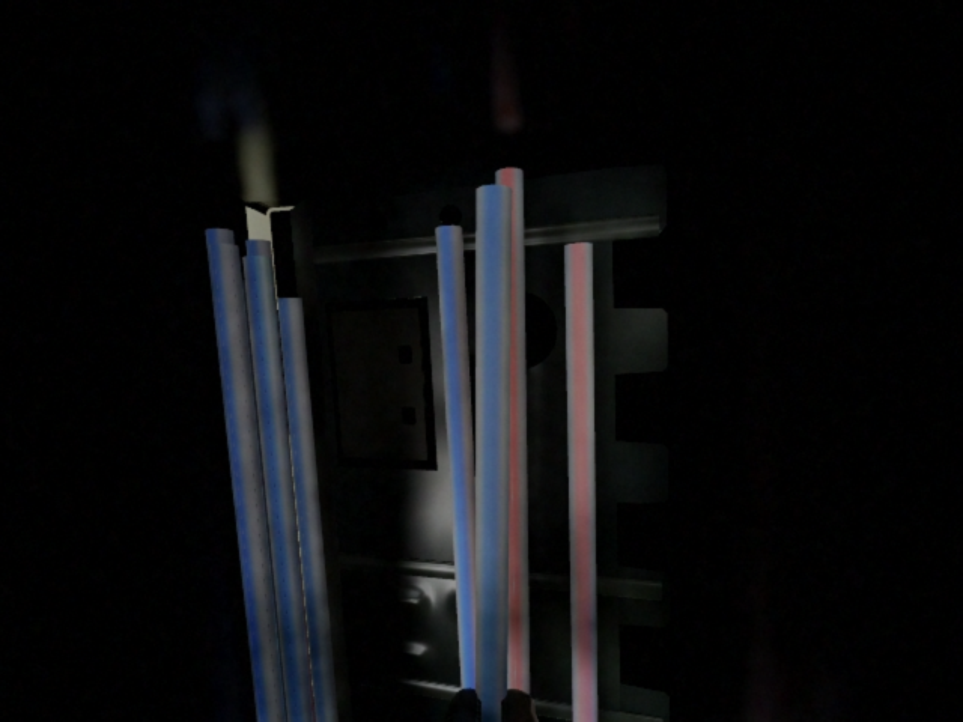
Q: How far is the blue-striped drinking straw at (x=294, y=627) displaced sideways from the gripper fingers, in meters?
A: left: 0.048 meters
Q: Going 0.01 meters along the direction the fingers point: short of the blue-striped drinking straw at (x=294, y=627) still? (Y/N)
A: Y
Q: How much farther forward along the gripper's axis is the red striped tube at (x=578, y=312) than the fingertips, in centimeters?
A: about 2.8 centimeters
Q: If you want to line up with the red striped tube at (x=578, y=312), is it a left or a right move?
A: right
